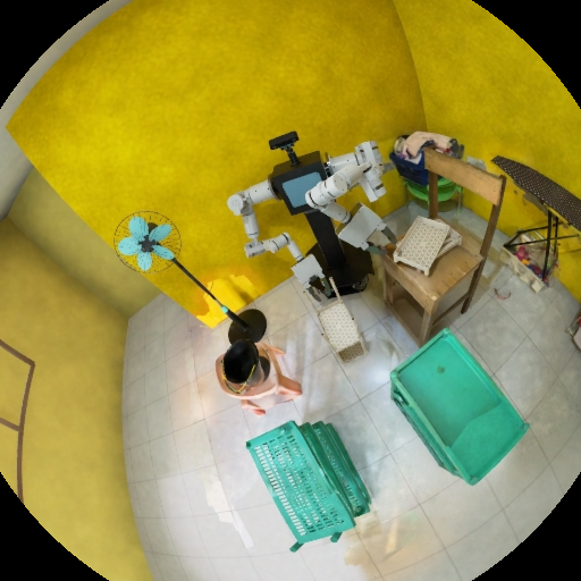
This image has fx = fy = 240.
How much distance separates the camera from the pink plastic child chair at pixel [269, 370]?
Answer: 146 centimeters
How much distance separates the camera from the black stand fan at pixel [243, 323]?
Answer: 199 centimeters
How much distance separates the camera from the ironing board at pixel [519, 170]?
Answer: 90 centimeters
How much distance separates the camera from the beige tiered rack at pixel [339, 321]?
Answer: 145 centimeters
